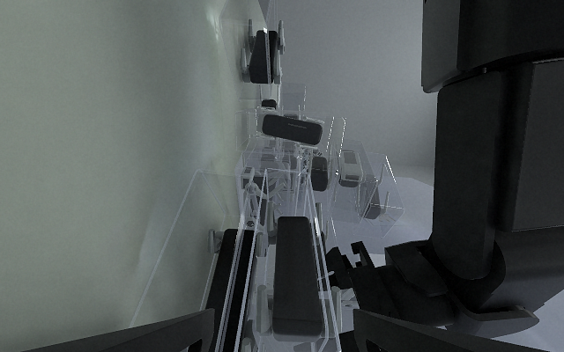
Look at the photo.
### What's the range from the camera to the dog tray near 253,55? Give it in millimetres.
223 millimetres.

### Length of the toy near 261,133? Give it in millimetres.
157 millimetres.

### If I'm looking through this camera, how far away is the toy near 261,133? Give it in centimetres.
26.4 centimetres.

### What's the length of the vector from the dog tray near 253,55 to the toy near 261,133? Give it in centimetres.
9.5 centimetres.

